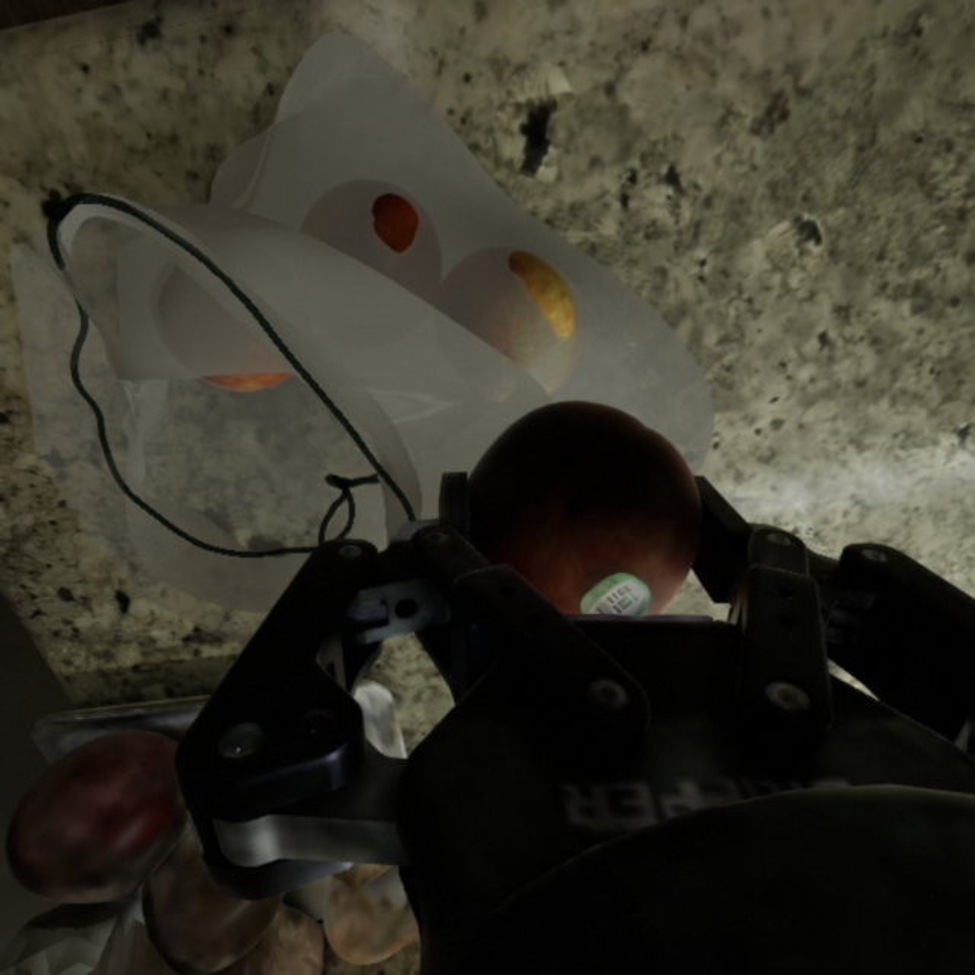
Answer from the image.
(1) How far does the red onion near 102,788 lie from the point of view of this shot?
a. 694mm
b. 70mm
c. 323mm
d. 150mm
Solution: c
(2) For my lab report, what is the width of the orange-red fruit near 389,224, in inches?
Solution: 0.8in
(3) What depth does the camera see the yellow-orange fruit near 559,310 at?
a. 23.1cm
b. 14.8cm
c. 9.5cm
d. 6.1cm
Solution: a
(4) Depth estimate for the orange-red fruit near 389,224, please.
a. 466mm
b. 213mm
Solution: b
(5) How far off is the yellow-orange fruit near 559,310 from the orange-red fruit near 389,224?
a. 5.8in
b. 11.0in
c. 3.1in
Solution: c
